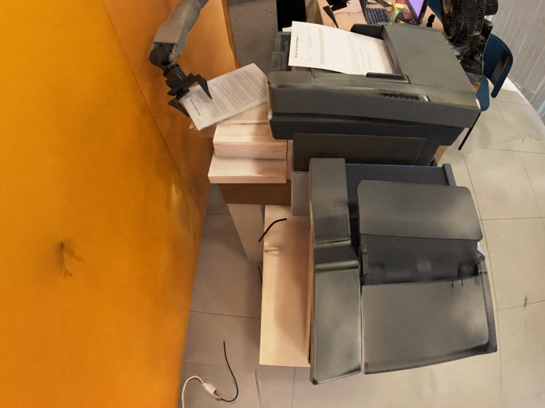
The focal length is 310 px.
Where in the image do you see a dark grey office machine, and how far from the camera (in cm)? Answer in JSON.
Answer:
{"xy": [412, 45], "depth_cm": 66.6}

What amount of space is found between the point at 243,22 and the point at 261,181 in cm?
61.0

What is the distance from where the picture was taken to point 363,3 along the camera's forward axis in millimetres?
764

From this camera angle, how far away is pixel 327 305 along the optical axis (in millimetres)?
492

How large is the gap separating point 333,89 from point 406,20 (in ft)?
4.36

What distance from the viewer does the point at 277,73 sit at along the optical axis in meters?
0.62

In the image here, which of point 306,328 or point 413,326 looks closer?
point 413,326

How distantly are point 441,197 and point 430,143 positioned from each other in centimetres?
21.8

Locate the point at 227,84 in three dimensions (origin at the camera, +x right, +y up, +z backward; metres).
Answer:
(-0.151, 0.404, -0.993)

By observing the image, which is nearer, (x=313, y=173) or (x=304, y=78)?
(x=304, y=78)

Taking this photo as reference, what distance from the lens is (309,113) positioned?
682 millimetres

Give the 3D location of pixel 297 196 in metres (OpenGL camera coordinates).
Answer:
(0.076, 0.023, -0.958)

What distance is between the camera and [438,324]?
44.8 cm

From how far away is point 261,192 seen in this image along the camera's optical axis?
1030 millimetres

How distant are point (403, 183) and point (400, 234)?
0.324 ft

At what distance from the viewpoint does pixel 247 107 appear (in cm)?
93.1

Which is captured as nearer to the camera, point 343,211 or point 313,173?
point 343,211

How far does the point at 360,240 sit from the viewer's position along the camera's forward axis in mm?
537
